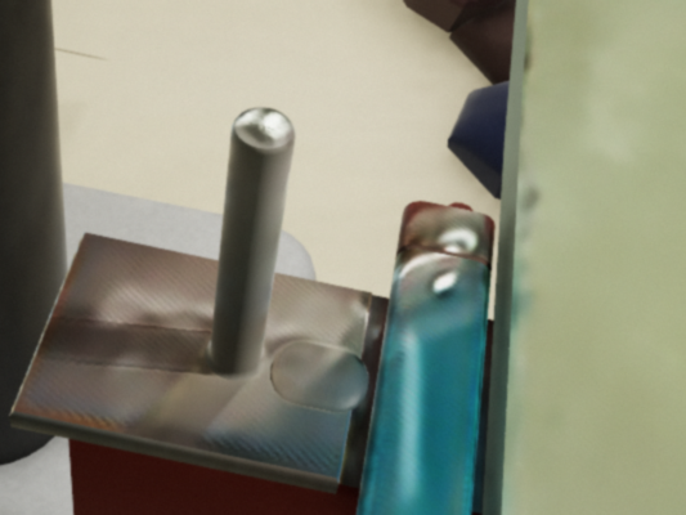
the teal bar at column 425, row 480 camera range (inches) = 9.0
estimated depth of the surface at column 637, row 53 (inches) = 12.2
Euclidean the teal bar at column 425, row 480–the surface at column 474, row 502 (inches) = 0.7
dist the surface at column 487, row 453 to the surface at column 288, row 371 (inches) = 1.8
